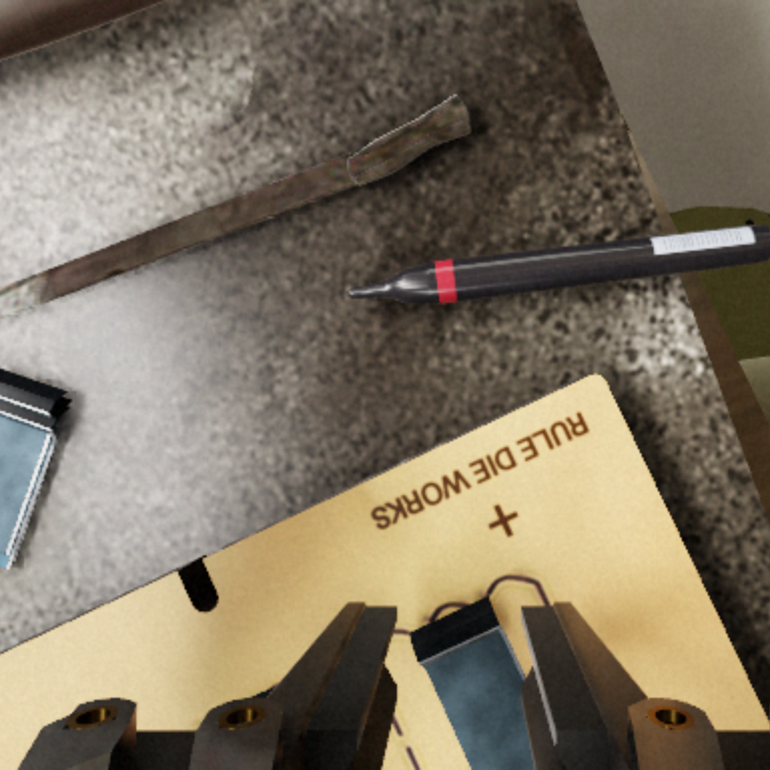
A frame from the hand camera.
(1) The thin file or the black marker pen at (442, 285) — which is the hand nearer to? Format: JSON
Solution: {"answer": "black marker pen"}
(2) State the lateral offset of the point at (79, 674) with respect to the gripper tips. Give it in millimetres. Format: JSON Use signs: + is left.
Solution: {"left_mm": 105}
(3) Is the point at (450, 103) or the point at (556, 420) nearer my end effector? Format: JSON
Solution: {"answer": "point at (556, 420)"}
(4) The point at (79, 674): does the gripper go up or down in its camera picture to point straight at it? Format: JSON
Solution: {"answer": "down"}
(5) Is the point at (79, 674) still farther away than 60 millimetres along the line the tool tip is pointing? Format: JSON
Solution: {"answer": false}
